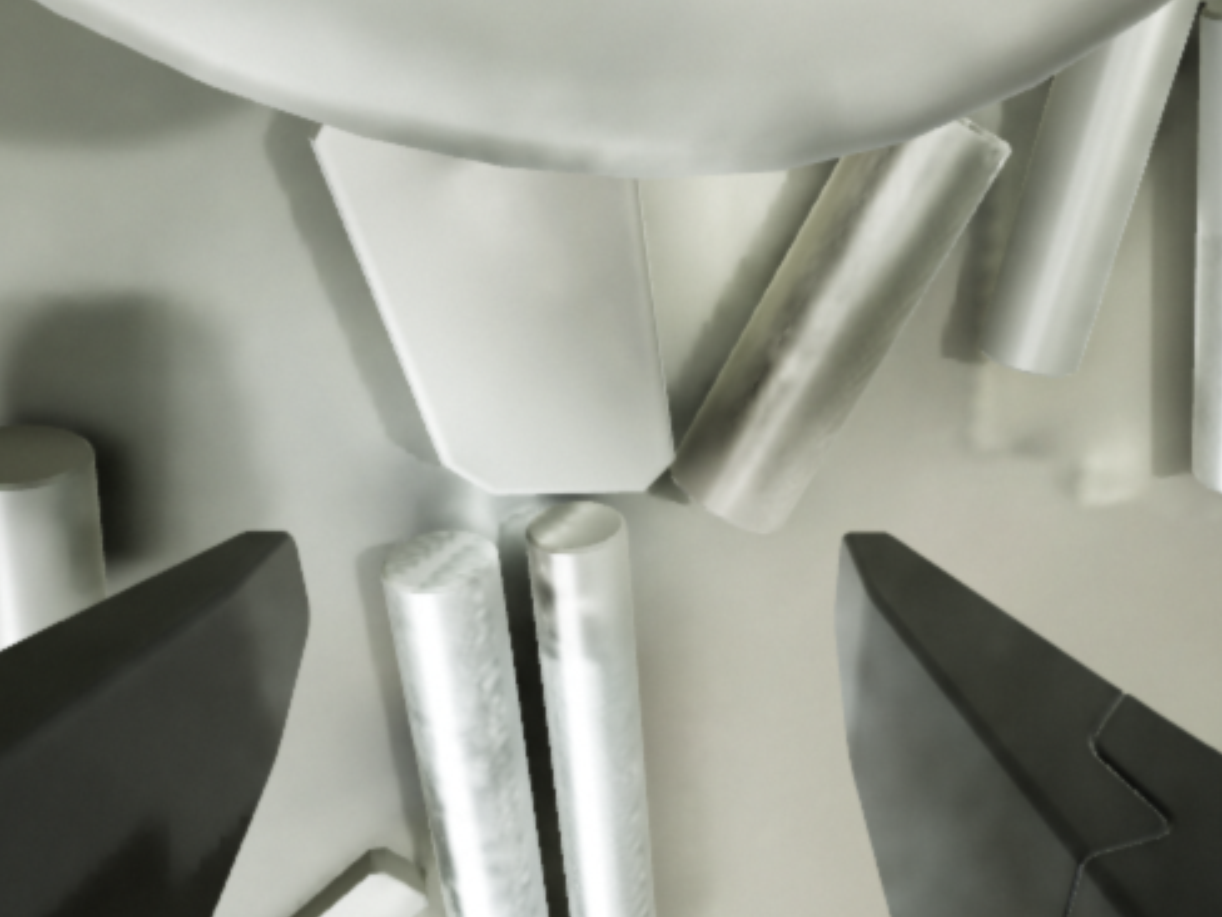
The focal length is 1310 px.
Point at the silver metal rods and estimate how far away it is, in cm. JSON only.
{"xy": [474, 818], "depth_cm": 36.0}
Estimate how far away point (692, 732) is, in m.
0.400
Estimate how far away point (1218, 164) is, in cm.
32.1
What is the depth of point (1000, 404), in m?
0.364
